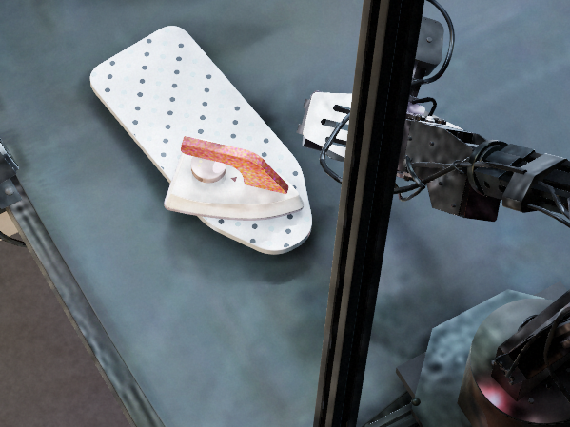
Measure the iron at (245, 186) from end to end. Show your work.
Real span ≈ 12.4 cm
Edge pixels: (174, 172), (300, 197)
Apparent span = √((300 - 174)² + (197 - 172)²) = 128 px
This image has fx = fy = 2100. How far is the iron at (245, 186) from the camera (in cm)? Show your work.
Depth = focal length × real span / apparent span = 2100 × 12.4 / 128 = 203.4 cm
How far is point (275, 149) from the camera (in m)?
2.044
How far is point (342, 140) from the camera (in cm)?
191.0
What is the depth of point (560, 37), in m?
2.169
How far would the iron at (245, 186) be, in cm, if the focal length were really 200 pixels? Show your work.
Depth = focal length × real span / apparent span = 200 × 12.4 / 128 = 19.4 cm
